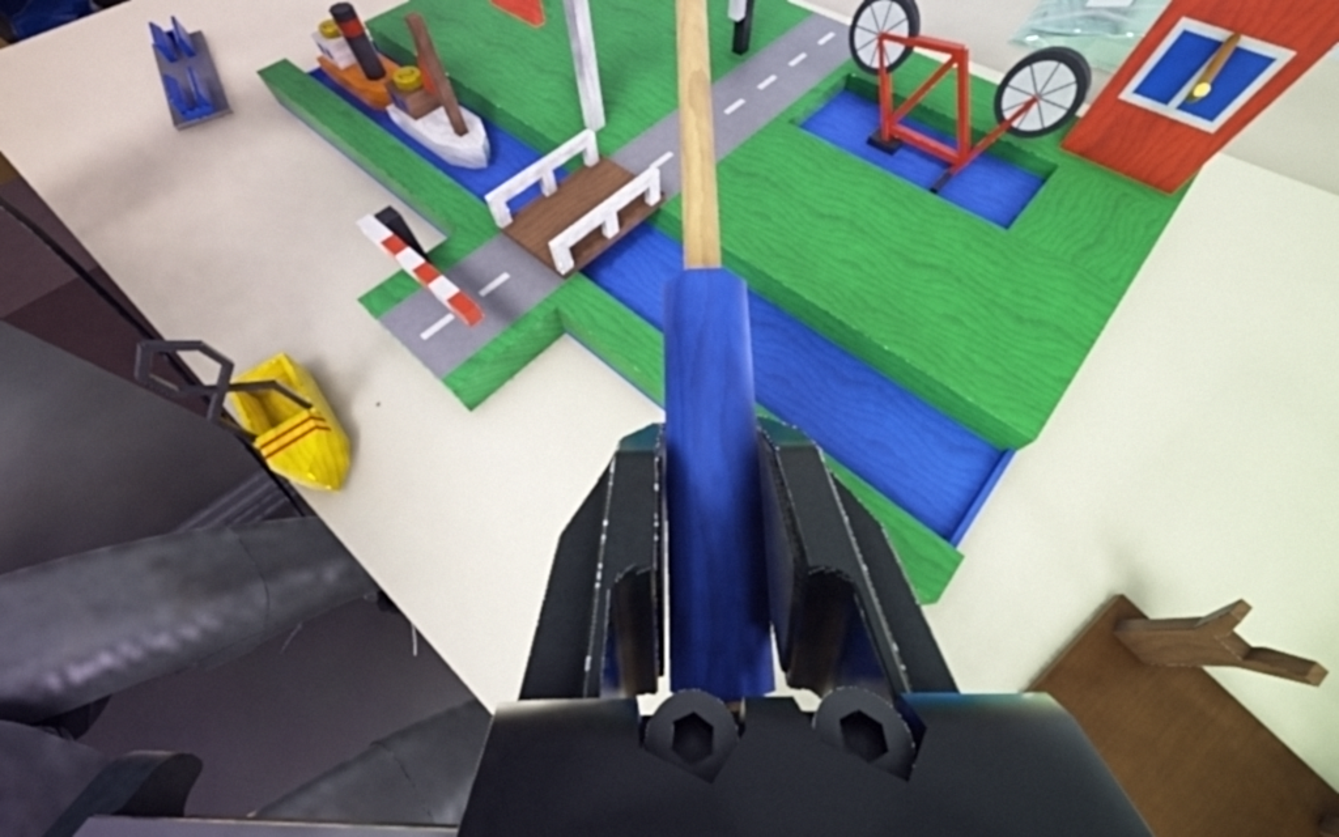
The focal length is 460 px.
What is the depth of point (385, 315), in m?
0.263
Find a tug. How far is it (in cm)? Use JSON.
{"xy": [357, 47], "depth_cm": 34.7}
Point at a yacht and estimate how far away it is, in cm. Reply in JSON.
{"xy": [421, 119], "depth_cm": 34.4}
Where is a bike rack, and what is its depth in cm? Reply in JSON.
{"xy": [188, 90], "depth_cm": 40.0}
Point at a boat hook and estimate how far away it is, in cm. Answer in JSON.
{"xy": [719, 556], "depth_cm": 7.9}
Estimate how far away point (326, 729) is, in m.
0.865
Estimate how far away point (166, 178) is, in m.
0.357
